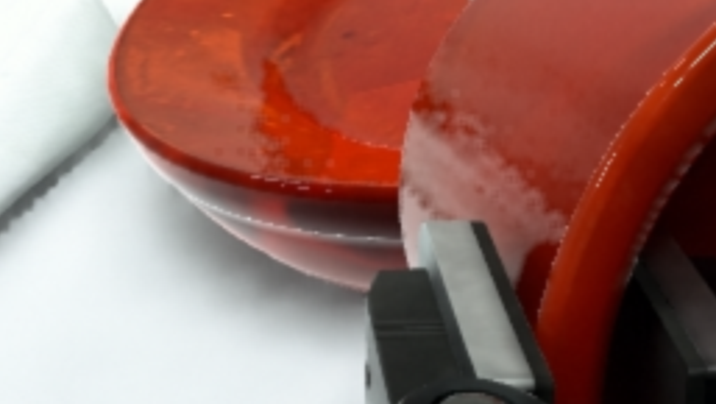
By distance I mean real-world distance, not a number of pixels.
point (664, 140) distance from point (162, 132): 20.4 cm.
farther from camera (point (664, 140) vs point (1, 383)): Point (1, 383).
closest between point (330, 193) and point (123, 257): Point (330, 193).
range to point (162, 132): 33.0 cm.
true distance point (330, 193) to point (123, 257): 9.6 cm.
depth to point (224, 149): 31.7 cm.
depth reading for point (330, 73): 38.2 cm.
